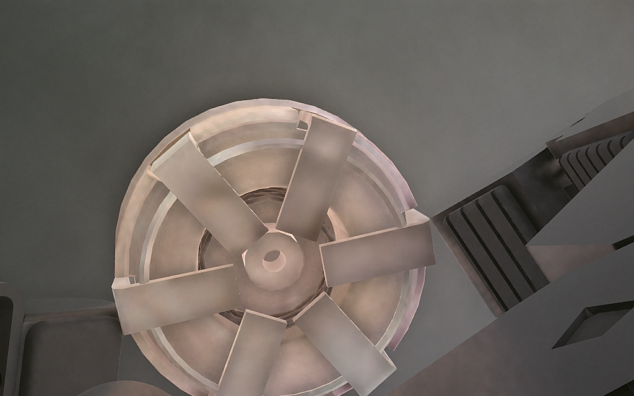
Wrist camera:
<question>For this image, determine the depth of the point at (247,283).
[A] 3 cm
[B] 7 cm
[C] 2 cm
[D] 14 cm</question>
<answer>D</answer>
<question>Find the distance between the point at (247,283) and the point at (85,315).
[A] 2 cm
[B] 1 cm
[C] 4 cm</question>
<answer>C</answer>
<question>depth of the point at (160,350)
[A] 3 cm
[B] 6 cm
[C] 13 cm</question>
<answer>C</answer>
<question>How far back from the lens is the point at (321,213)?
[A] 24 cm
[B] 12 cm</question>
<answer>B</answer>
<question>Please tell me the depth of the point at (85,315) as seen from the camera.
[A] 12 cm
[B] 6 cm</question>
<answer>A</answer>
